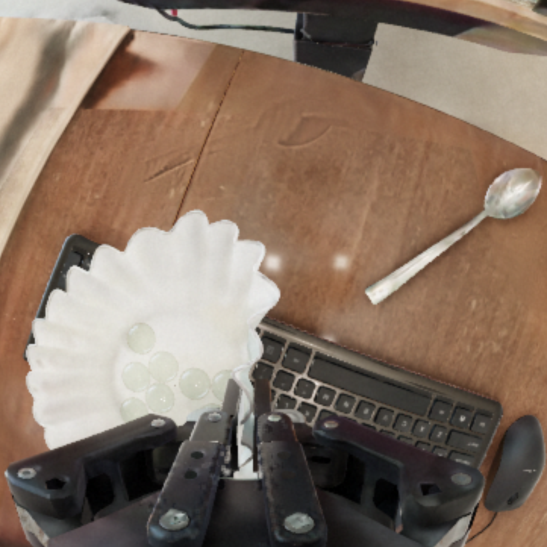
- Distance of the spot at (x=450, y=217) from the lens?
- Roughly 33.8 cm
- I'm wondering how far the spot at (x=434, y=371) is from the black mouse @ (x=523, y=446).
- Roughly 12.7 cm
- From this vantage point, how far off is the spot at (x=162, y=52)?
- Roughly 35.5 cm
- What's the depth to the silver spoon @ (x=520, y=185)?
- Roughly 32.5 cm
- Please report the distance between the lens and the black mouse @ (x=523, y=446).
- Roughly 30.4 cm
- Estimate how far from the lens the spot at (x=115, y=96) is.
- Roughly 35.6 cm
